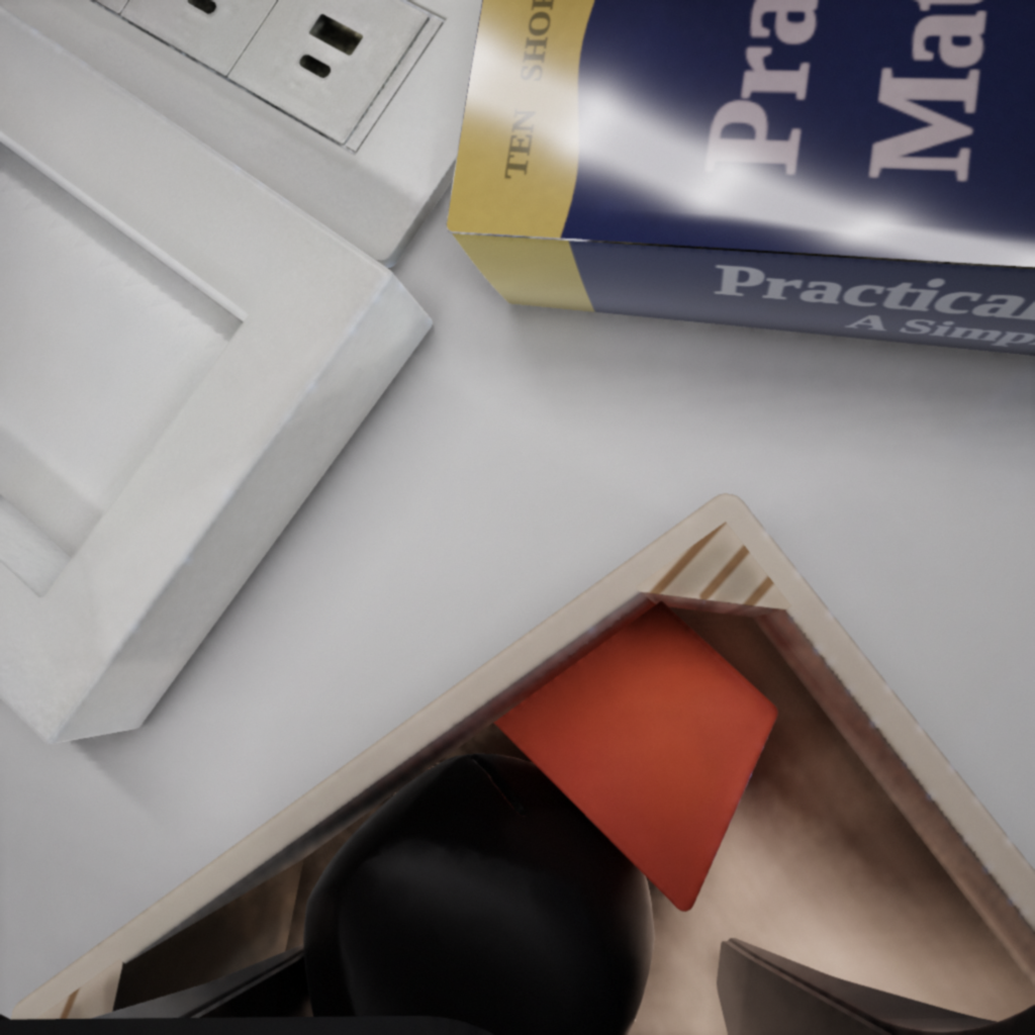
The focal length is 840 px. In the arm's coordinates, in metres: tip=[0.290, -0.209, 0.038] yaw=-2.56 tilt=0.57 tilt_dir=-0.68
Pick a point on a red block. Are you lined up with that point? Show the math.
Red block: pixel (661, 689)
Going straight down, the gripper lands at: (541, 921)
Gap right in the image ≈ 0.027 m
Gap up in the image ≈ 0.048 m
Image right, in the arm's axes = (cos(yaw), sin(yaw)) = (cos(-2.56), sin(-2.56)) = (-0.836, -0.549)
Image up, in the arm's axes = (-sin(yaw), cos(yaw)) = (0.549, -0.836)
Move = gap right × image right + gap up × image up = 0.027 × (-0.836, -0.549) + 0.048 × (0.549, -0.836) = (0.004, -0.055) m
Goal = tip + move = (0.290, -0.209) + (0.004, -0.055) = (0.294, -0.264) m
Distance to move = √(0.004² + (-0.055)²) = 0.055 m
Lined up (within 0.02 m)? 0.055 ≥ 0.02, so no
